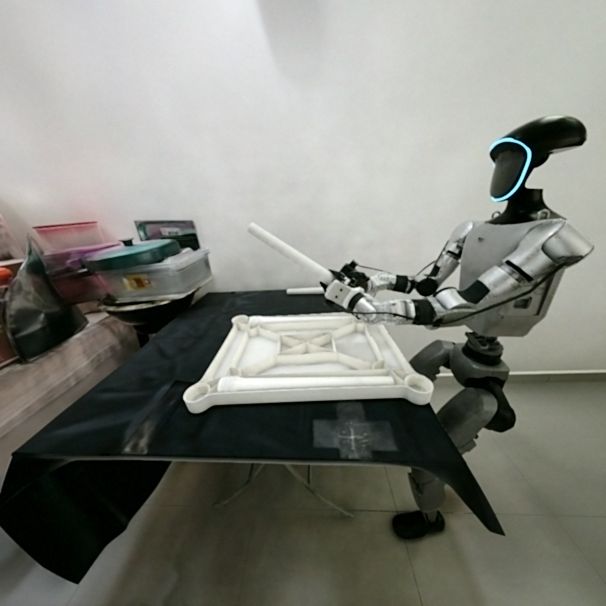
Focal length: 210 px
Operator: Depth-wise, how much farther is the pot lid at pixel (103,260) than the white table leg at pixel (257,231)? [cm] No need to be exact. Just the number.
Robot: 23
Operator: Depth-wise, how much farther is the point at (206,261) than the point at (119,528)? [cm] No need to be exact. Just the number.
Robot: 40
Operator: Depth-wise, how much farther is the point at (560,451) than the point at (31,280)? [cm] No need to be exact. Just the number.
Robot: 28
Operator: Depth-wise, how much farther is the point at (140,561) than the point at (384,370)? [cm] No need to be exact. Just the number.
Robot: 28
Operator: What distance separates the point at (325,487) from the camera? [cm] No need to be exact. Just the number.
Robot: 98
Operator: Estimate how far the pot lid at pixel (103,260) lies from the point at (140,561) in the physical scene. [cm] No need to be exact. Just the number.
Robot: 117
Operator: Let me check the distance from the point at (206,261) to the white table leg at pixel (257,231). [cm] No need to be exact. Just the number.
Robot: 64
Operator: Let me check the distance from the point at (560,451) to the point at (31,280). [cm] No need to be exact. Just the number.
Robot: 242
